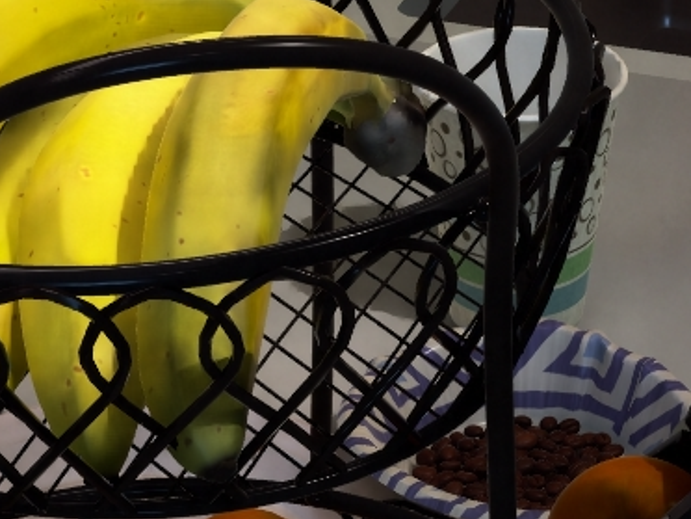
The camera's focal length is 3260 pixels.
The distance from the camera to pixel column 320, row 144 is 1009 mm.
In camera coordinates, pixel column 4, row 413 has a depth of 1321 mm.
By my estimate, pixel column 268, row 181 is 822 mm from the camera.
